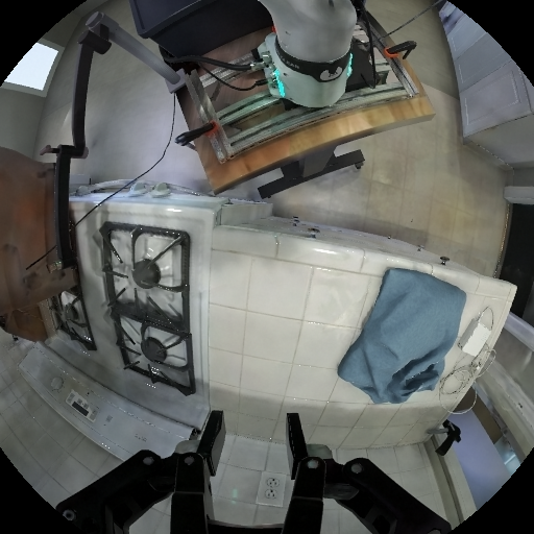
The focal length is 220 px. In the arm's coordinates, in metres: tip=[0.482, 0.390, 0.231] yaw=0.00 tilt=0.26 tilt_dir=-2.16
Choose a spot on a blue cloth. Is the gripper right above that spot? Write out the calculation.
Blue cloth: pixel (386, 350)
Spot straight below the gripper: (287, 276)
Offset right in the image ≈ 0.192 m
Offset up in the image ≈ -0.119 m
Image right, in the arm's axes = (cos(yaw), sin(yaw)) = (cos(0.00), sin(0.00)) = (1.000, 0.000)
Image up, in the arm's axes = (-sin(yaw), cos(yaw)) = (0.000, 1.000)
Move = offset right * image right + offset up * image up = 0.192 * (1.000, 0.000) + (-0.119) * (0.000, 1.000) = (0.192, -0.119) m
Goal = tip + move = (0.482, 0.390) + (0.192, -0.119) = (0.674, 0.271) m
Distance to move = sqrt(0.192^2 + (-0.119)^2) = 0.226 m
Lined up (within 0.02 m)? 0.226 >= 0.02, so no
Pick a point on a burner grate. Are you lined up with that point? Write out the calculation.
Burner grate: pixel (177, 325)
Spot straight below the gripper: (287, 276)
Offset right in the image ≈ -0.238 m
Offset up in the image ≈ -0.124 m
Image right, in the arm's axes = (cos(yaw), sin(yaw)) = (cos(0.00), sin(0.00)) = (1.000, 0.000)
Image up, in the arm's axes = (-sin(yaw), cos(yaw)) = (0.000, 1.000)
Move = offset right * image right + offset up * image up = -0.238 * (1.000, 0.000) + (-0.124) * (0.000, 1.000) = (-0.238, -0.124) m
Goal = tip + move = (0.482, 0.390) + (-0.238, -0.124) = (0.244, 0.266) m
Distance to move = sqrt((-0.238)^2 + (-0.124)^2) = 0.268 m
Lined up (within 0.02 m)? 0.268 >= 0.02, so no
